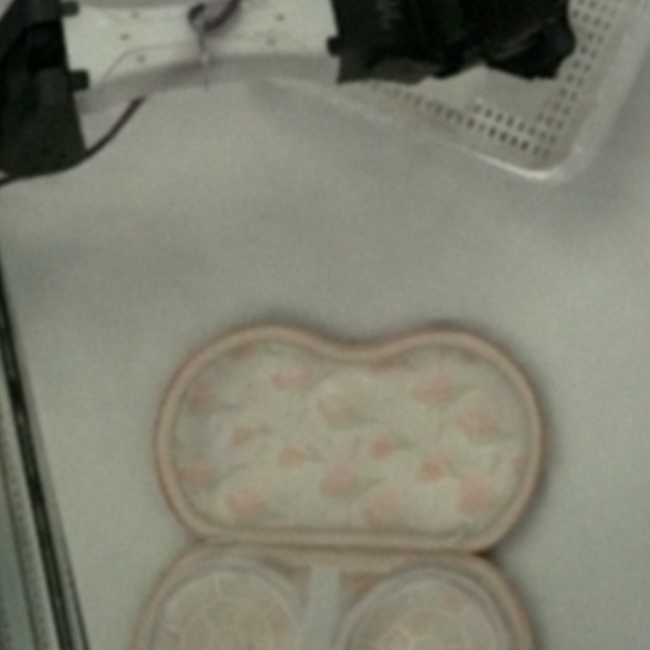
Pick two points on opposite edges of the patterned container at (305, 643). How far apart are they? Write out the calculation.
Real span ≈ 28.9 cm
Edge pixels: (161, 573), (512, 588)
Span in pixels = √((512 − 161)² + (588 − 573)²) = 351 px
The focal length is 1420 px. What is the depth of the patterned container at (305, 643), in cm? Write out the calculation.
Depth = focal length × real span / span in pixels = 1420 × 28.9 / 351 = 116.9 cm
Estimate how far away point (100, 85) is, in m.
0.935
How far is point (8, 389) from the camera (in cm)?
125.1
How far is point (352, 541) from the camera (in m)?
1.144
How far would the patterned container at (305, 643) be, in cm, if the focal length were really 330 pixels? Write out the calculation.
Depth = focal length × real span / span in pixels = 330 × 28.9 / 351 = 27.2 cm
